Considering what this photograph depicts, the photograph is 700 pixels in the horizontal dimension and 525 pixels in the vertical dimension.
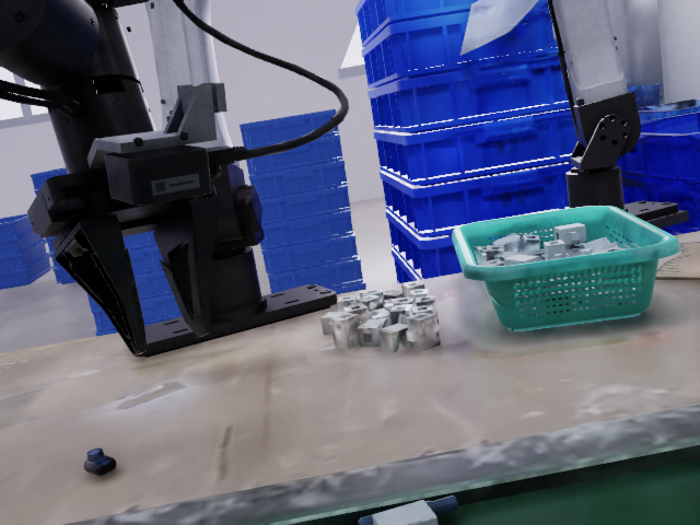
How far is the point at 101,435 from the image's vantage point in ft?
1.657

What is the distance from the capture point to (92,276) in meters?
0.451

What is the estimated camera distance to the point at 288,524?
13.95 inches

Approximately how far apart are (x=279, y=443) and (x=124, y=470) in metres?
0.092

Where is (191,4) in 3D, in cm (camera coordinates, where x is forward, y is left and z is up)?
(66.8, 13.9, 22.6)

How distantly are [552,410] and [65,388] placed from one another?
0.395 m

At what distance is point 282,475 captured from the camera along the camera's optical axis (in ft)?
1.335

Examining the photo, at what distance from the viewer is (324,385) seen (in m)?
0.532

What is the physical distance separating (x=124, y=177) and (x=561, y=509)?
257 mm

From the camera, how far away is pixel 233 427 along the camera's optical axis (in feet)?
1.587

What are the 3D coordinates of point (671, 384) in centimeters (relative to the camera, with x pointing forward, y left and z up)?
(44.2, -18.7, -7.1)

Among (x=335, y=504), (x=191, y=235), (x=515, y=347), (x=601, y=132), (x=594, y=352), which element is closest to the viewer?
(x=335, y=504)

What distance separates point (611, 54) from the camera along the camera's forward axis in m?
0.849

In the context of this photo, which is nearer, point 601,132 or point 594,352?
point 594,352

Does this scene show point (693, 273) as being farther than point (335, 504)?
Yes

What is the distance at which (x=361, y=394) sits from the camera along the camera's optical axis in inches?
19.85

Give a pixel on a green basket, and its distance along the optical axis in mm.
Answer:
[617, 219], 678 mm

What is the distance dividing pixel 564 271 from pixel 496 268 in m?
0.048
